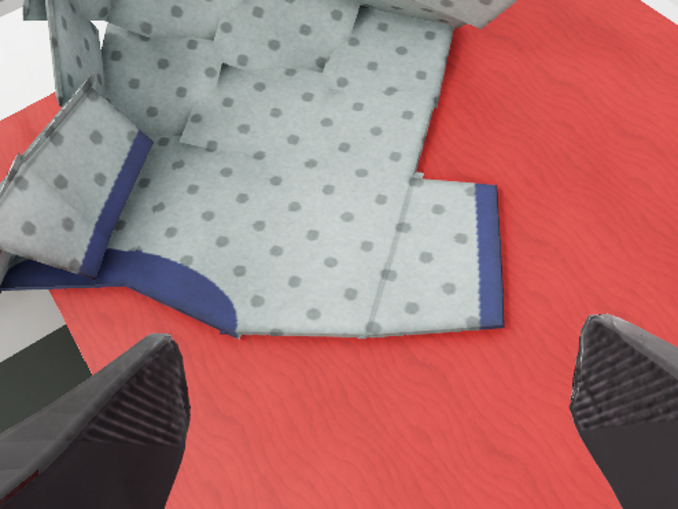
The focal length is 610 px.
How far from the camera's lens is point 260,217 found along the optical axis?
0.40 m

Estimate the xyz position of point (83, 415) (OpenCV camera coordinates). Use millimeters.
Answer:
(-35, 22, 83)

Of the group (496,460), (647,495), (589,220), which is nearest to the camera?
(647,495)

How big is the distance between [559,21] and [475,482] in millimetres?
348

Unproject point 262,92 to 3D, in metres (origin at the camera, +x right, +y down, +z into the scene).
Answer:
(-0.055, -0.116, 0.444)

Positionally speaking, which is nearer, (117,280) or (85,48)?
(117,280)

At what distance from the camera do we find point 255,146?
42.8 centimetres

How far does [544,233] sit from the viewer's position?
1.250 ft

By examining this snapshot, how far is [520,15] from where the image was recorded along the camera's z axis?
18.80 inches

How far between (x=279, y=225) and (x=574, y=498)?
0.23 metres

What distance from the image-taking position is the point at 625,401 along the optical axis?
0.322 feet

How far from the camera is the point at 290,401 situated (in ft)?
1.12

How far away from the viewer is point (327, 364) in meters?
0.35

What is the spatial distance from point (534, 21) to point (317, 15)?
0.544 ft

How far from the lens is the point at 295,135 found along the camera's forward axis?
0.43 m

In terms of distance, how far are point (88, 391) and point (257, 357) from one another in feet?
0.89

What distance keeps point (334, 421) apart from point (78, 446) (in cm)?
26.7

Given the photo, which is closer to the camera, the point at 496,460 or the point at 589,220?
the point at 496,460

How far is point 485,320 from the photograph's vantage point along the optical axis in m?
0.35

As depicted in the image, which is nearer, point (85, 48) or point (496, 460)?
point (496, 460)

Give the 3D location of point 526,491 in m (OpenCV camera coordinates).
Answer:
(0.095, 0.121, 0.308)

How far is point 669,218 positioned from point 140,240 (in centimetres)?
33.4

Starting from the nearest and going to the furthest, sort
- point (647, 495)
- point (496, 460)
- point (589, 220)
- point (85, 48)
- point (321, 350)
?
1. point (647, 495)
2. point (496, 460)
3. point (321, 350)
4. point (589, 220)
5. point (85, 48)
